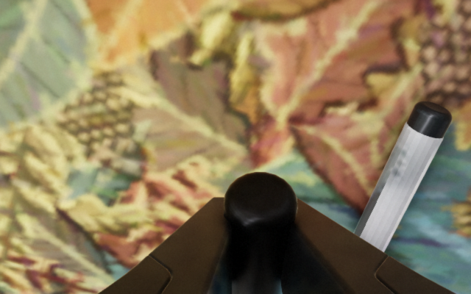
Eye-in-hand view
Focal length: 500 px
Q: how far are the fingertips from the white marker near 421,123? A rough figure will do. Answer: 10 centimetres
